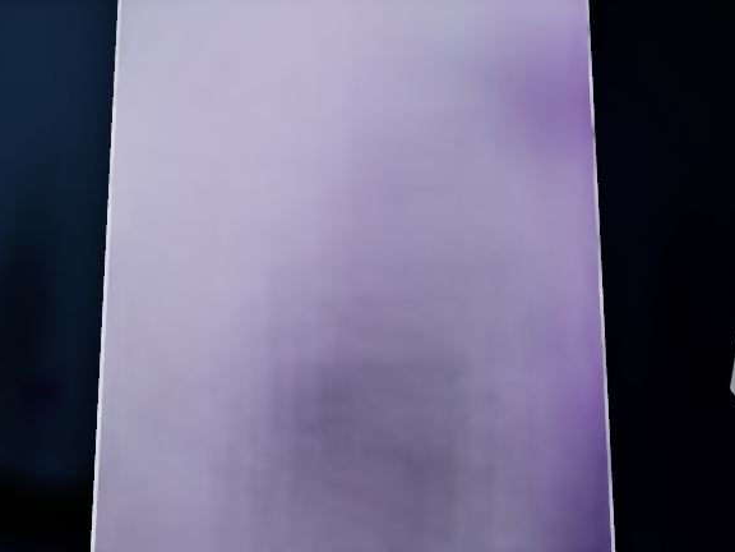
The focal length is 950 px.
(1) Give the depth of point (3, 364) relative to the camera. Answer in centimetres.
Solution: Roughly 12.5 cm.
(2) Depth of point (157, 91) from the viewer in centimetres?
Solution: Roughly 12.0 cm.
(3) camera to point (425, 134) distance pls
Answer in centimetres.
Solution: Roughly 12.0 cm.
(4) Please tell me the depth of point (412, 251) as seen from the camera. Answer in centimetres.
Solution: Roughly 11.7 cm.
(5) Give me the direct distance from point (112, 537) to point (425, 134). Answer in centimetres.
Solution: Roughly 6.2 cm.
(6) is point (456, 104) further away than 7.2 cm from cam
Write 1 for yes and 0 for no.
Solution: 1
